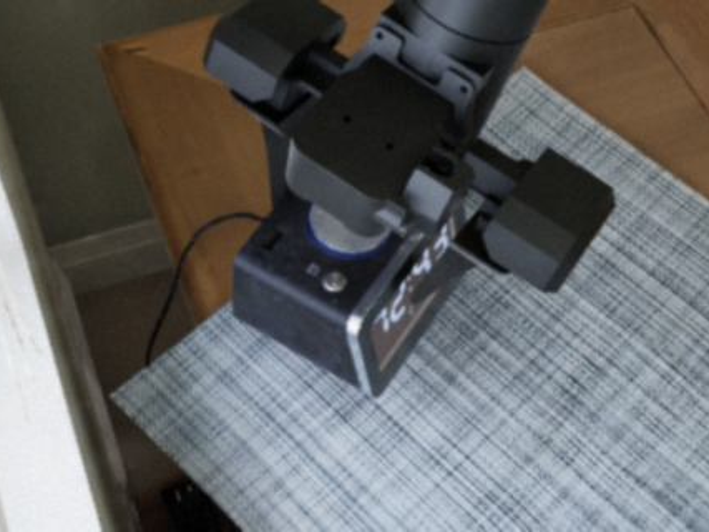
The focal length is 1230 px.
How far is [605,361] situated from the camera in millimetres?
660

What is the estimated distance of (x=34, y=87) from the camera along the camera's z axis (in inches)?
45.09

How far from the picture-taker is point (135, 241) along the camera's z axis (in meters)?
1.380

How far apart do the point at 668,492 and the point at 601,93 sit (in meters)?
0.266

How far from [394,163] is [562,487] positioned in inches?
9.07

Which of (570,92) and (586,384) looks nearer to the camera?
(586,384)

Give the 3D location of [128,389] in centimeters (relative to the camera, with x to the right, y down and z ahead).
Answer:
(-11.7, 6.4, 63.9)

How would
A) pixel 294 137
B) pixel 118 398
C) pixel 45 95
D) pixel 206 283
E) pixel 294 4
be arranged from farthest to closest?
1. pixel 45 95
2. pixel 206 283
3. pixel 118 398
4. pixel 294 4
5. pixel 294 137

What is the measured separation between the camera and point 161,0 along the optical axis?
3.660ft

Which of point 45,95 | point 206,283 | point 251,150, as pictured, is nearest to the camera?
point 206,283

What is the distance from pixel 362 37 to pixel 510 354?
24.2cm

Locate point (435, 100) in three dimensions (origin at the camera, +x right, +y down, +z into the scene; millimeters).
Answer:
(32, -65, 485)

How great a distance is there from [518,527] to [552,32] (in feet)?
1.115

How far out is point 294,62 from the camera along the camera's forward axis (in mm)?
531

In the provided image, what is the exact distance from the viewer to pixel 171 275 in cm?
143.6

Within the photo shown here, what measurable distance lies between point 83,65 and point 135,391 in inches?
22.94

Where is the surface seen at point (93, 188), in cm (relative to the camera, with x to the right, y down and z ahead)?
(-27.4, -8.1, 129.6)

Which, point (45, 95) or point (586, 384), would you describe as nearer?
point (586, 384)

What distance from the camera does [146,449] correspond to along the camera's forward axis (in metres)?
1.315

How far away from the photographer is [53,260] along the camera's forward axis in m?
1.356

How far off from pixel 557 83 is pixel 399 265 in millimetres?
251

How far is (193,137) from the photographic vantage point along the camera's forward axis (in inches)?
28.97

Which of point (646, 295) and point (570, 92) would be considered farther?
point (570, 92)
